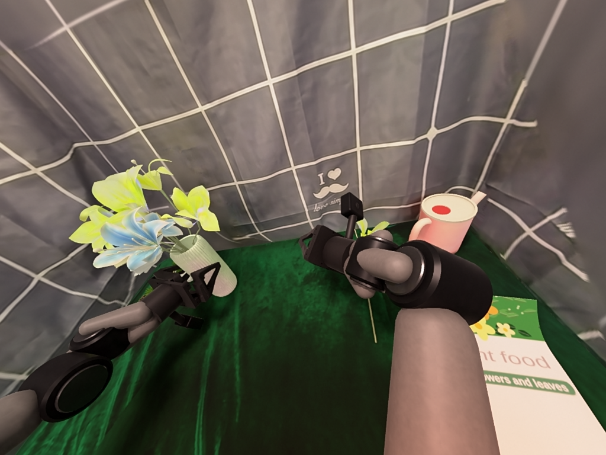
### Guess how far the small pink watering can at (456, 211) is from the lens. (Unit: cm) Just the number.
36.2

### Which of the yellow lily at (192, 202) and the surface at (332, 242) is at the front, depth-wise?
surface at (332, 242)

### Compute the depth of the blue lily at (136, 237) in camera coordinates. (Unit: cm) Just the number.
31.0

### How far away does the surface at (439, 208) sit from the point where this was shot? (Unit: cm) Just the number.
42.8

